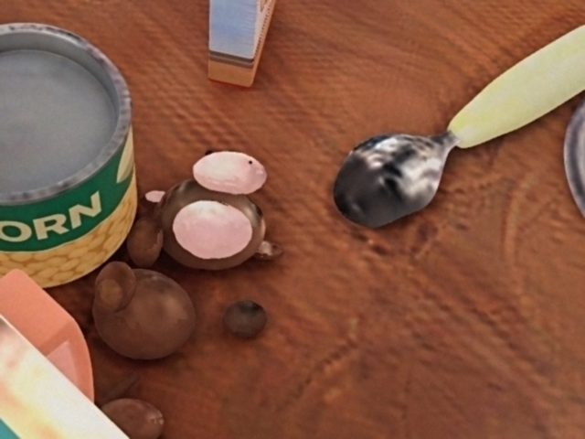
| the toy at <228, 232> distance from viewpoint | 30.6cm |
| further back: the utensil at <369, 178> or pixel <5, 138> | the utensil at <369, 178> |
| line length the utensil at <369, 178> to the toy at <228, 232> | 6.4cm |
